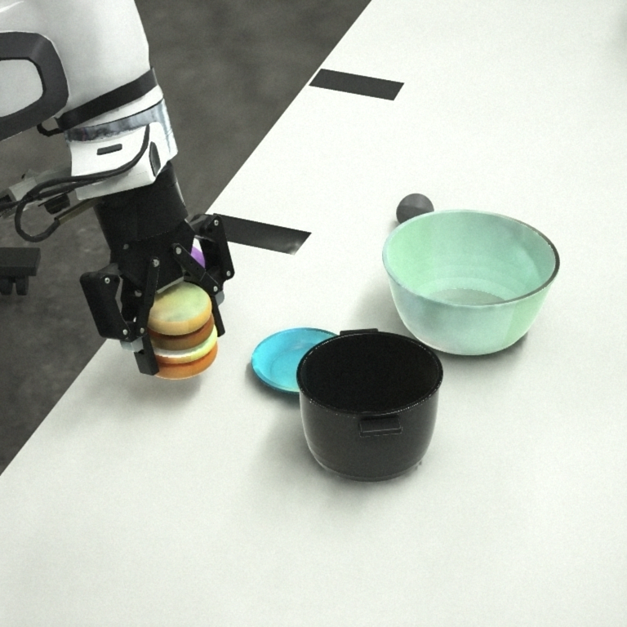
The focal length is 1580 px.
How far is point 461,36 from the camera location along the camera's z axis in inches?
79.17

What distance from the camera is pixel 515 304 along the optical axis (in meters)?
1.383

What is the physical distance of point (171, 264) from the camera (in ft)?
4.390

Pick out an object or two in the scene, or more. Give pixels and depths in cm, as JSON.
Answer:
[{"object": "green bowl", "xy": [438, 255], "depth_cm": 151.3}, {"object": "black pot", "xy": [387, 407], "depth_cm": 136.7}]

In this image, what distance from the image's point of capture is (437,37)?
200.6 cm

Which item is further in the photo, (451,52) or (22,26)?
(451,52)

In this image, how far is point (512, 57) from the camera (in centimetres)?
196.2

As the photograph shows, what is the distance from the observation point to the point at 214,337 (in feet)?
4.470

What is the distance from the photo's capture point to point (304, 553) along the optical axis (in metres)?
1.228

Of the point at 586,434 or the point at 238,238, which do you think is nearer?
the point at 586,434

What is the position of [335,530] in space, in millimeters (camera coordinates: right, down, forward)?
(18, 172, 1251)

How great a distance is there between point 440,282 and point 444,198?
0.183 meters

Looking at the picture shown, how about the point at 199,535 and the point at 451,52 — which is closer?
the point at 199,535

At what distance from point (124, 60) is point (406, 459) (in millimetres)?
392

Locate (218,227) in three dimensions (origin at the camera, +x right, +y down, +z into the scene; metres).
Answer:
(-0.082, -0.075, 1.367)

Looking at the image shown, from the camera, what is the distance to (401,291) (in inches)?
55.51

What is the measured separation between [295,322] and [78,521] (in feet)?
1.069

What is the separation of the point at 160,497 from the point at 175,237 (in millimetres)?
222
